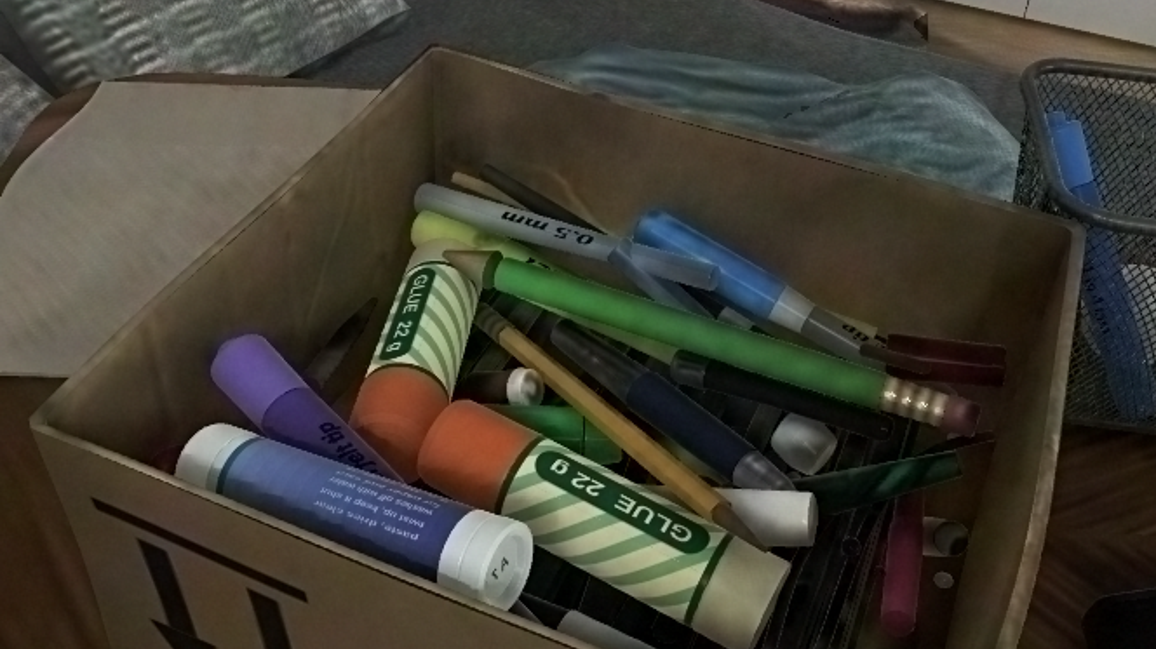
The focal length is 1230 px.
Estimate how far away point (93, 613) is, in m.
0.38
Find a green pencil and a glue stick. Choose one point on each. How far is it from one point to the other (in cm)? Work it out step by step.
Green pencil: pixel (744, 347), depth ≈ 37.4 cm
Glue stick: pixel (413, 336), depth ≈ 37.3 cm
Difference across the image ≈ 10.0 cm
Depth difference = 37.4 - 37.3 = 0.1 cm
Distance = √(difference across the image² + depth difference²) = √(10.0² + 0.1²) = 10.0 cm
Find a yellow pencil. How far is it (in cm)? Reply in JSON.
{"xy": [707, 496], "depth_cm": 31.2}
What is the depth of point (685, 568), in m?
0.31
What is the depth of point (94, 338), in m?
0.46
